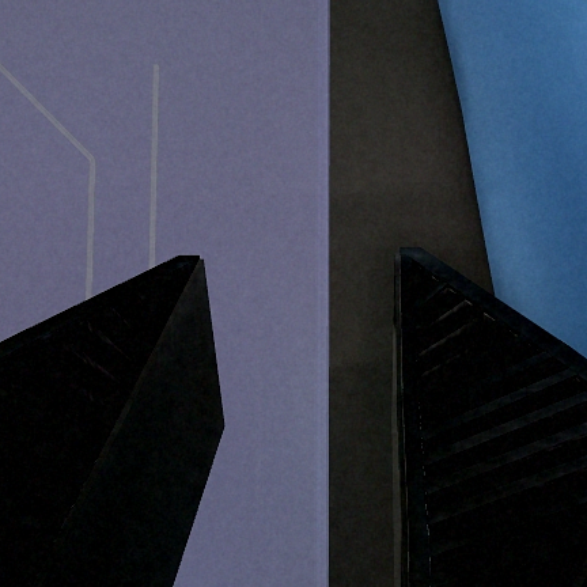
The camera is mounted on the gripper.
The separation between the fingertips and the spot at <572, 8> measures 63 millimetres.
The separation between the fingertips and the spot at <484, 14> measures 57 millimetres.
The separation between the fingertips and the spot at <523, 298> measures 34 millimetres.
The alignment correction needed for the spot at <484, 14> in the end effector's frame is 25 millimetres to the right and 34 millimetres up.
